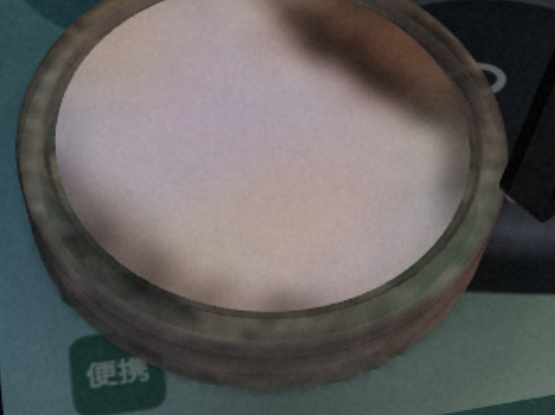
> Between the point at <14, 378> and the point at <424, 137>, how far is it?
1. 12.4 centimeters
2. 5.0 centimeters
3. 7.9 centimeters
3.
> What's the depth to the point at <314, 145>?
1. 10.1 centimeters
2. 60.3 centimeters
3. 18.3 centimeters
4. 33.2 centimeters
3.
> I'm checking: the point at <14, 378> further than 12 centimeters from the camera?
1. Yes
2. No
1.
